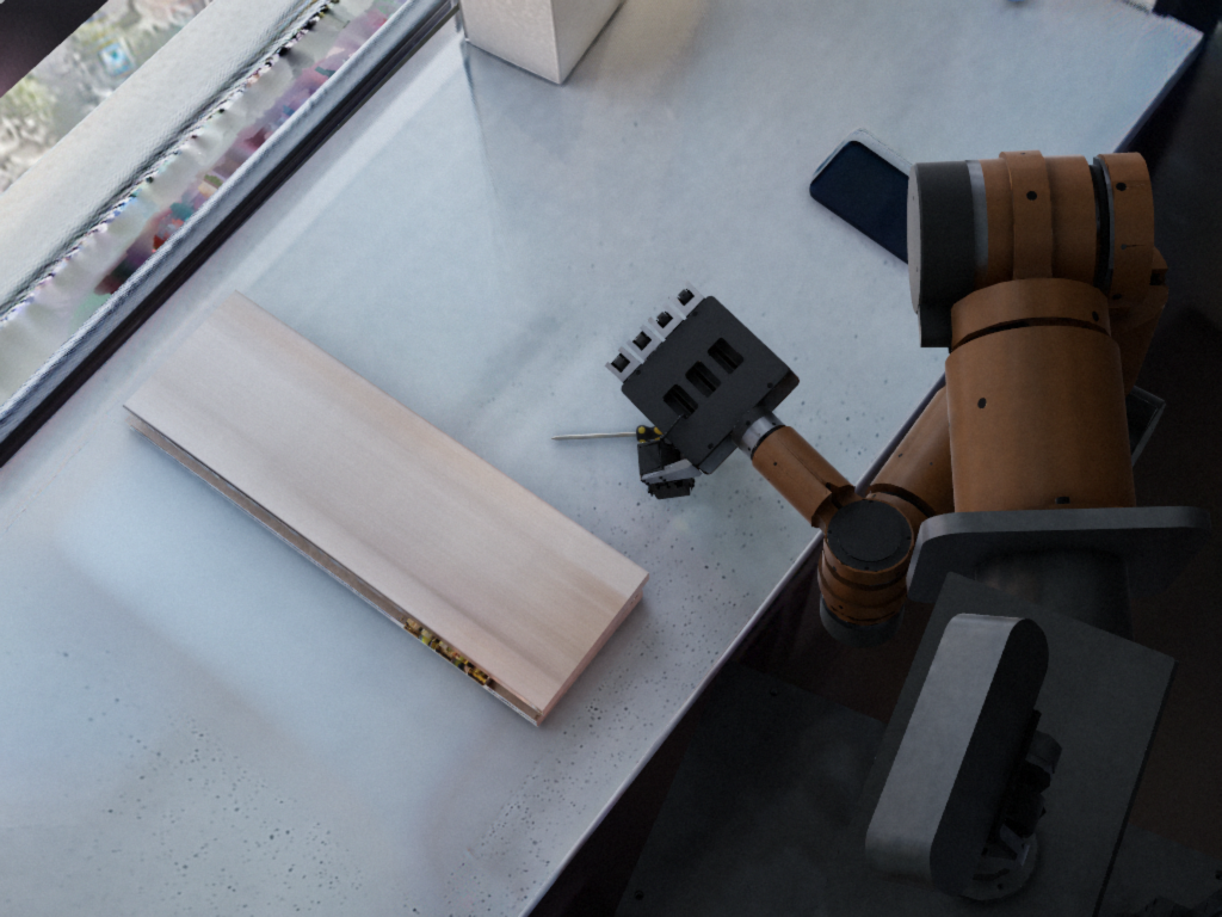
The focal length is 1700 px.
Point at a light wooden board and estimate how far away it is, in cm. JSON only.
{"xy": [559, 579], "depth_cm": 163.0}
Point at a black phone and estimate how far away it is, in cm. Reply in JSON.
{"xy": [858, 179], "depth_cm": 186.7}
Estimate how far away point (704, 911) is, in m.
1.71
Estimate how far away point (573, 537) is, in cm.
164.6
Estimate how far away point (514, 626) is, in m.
1.61
